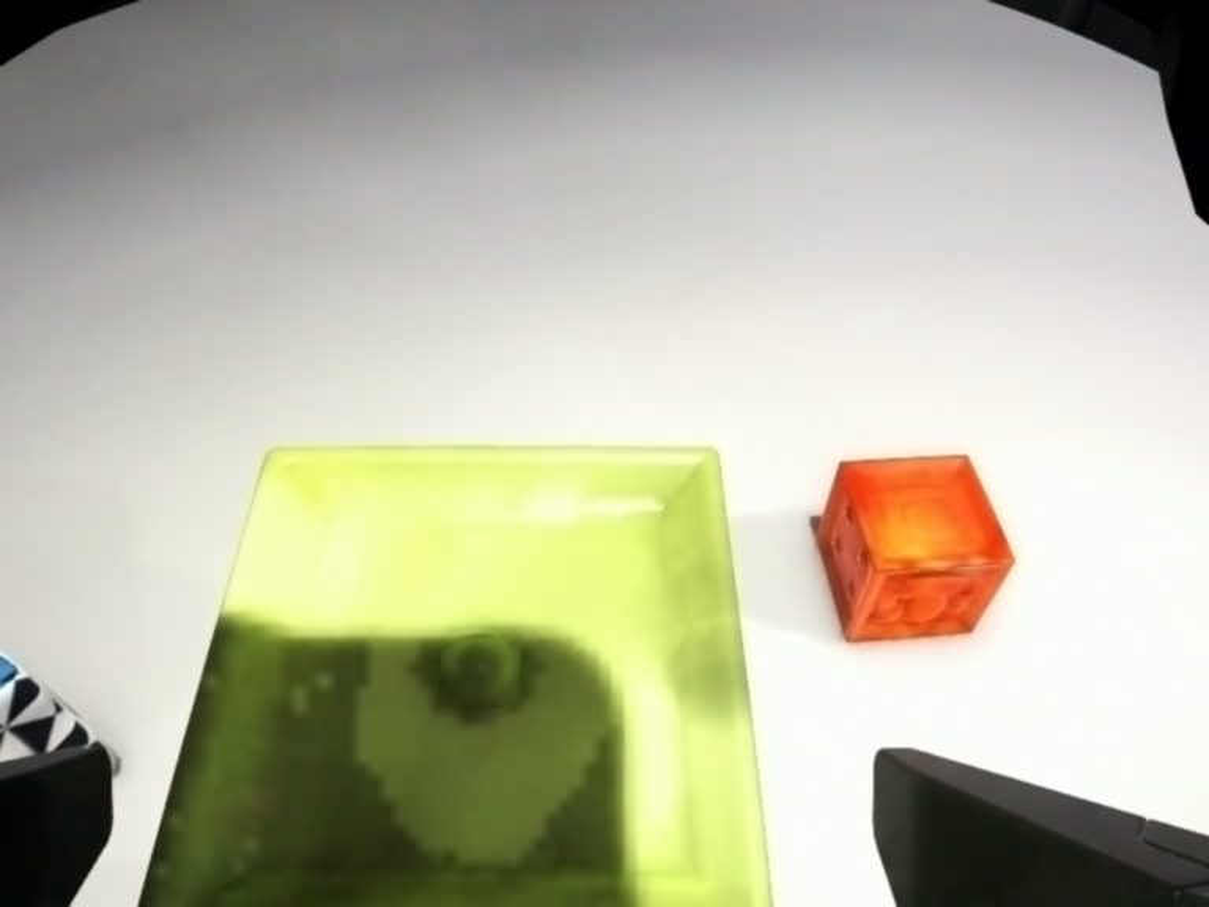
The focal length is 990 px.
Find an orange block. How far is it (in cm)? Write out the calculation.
Pixel: (882, 556)
Endpoints: (907, 458), (922, 637)
Span in pixels = √((922 − 907)² + (637 − 458)²) = 180 px
Physical span ≈ 7.3 cm
Distance from the camera = focal length × physical span / span in pixels = 990 × 7.3 / 180 = 40.1 cm
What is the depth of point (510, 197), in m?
0.602
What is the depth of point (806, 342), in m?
0.519
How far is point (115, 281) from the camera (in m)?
0.550
